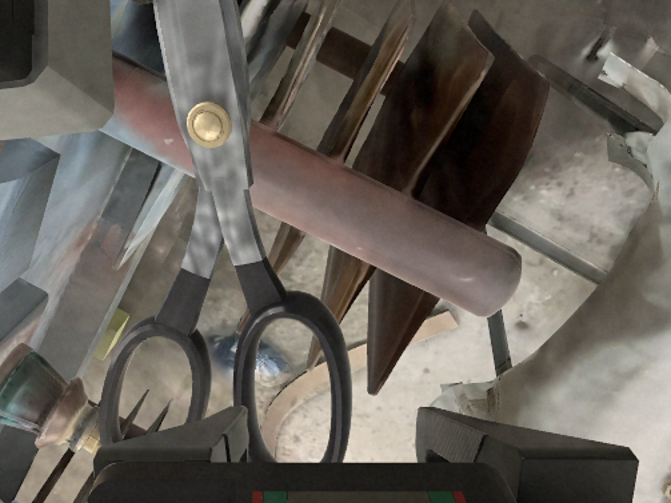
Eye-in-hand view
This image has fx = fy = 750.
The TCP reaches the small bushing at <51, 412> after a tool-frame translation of 6.1 inches to the left, 4.6 inches down and 9.2 inches forward.
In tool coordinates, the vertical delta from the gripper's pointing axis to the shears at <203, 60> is 3.8 inches up.
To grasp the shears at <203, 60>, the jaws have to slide left.
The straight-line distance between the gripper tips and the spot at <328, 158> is 11.6 inches.
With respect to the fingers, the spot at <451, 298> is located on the right.
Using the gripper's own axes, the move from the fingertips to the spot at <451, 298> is 3.8 inches to the right, 2.1 inches down and 10.6 inches forward.
